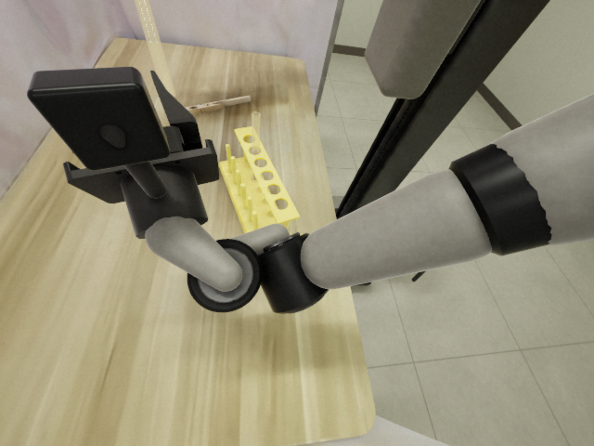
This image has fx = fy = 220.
dist the wooden test tube holder @ (202, 107) to the yellow test tube rack @ (260, 203)	12.8 inches
dist the translucent test tube @ (145, 4) to the surface at (250, 357)	17.2 inches
dist the clear test tube @ (256, 129) to the surface at (436, 109)	16.6 inches
dist the surface at (26, 341) to the surface at (297, 382)	14.3 inches
dist the surface at (396, 200) to the surface at (131, 317)	15.2 inches
camera range to the wooden test tube holder @ (202, 107)	22.2 inches
the clear test tube @ (256, 129) rearward offset from the translucent test tube @ (145, 4)	5.7 inches
the yellow test tube rack @ (260, 203) camera range	17.5 inches
